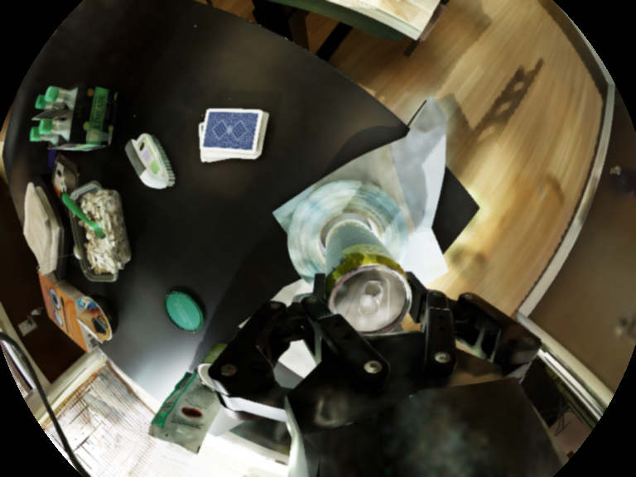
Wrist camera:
Question: Does the green round lid at (186, 304) lie closer than 20 cm to the tips of the claw?
Answer: no

